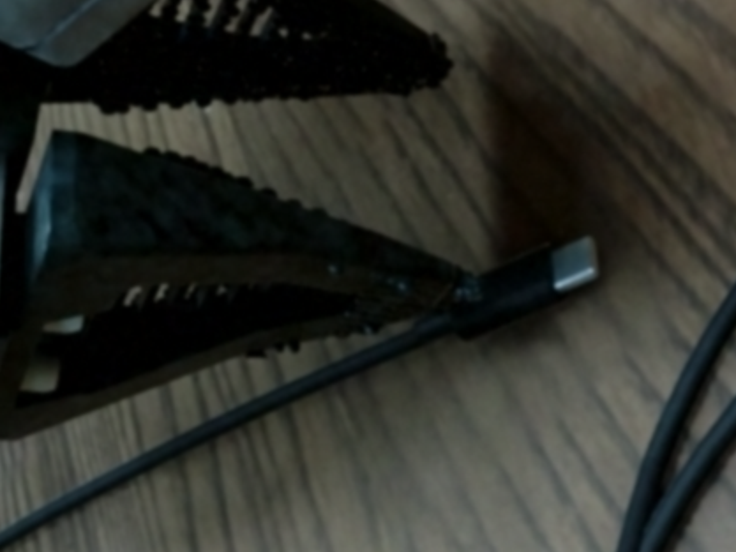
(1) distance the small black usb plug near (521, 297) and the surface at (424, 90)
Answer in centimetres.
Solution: Approximately 6.8 cm.
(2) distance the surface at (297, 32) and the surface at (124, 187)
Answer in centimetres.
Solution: Approximately 7.2 cm.
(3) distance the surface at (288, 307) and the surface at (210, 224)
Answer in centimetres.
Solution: Approximately 3.9 cm.
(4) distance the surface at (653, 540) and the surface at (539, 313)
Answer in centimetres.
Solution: Approximately 5.5 cm.
